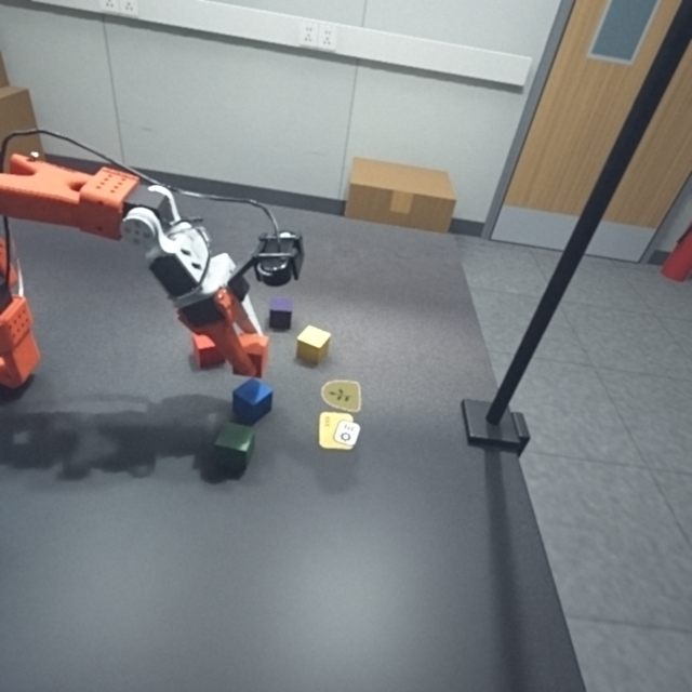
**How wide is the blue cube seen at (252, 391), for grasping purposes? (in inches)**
~1.7 inches

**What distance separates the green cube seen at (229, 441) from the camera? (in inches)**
~17.0 inches

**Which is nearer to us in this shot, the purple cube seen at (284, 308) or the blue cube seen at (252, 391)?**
The blue cube

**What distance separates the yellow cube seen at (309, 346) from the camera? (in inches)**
~22.2 inches

